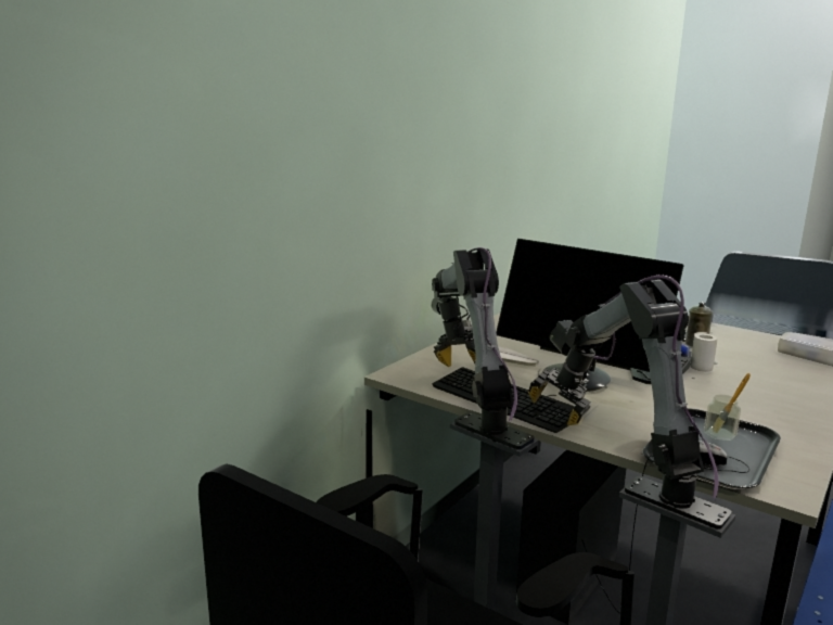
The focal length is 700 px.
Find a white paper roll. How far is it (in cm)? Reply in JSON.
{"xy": [708, 351], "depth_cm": 213.2}
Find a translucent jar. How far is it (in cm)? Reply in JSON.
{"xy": [727, 424], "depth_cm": 170.4}
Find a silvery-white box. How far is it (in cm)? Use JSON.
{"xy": [799, 342], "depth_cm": 227.7}
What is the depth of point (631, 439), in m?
1.72
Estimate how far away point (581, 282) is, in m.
2.04
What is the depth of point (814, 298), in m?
2.87
